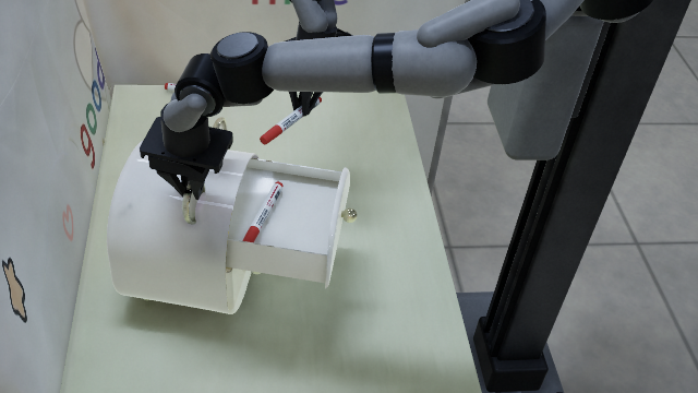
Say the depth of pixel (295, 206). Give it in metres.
Around 1.20 m
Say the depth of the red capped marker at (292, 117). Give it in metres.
Around 1.22 m
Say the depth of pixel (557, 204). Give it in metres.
Around 1.46 m
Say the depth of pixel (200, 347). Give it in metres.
Around 1.19 m
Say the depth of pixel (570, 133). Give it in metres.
Around 1.36 m
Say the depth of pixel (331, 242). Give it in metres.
Around 1.08 m
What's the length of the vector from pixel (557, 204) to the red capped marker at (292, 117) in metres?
Around 0.54 m
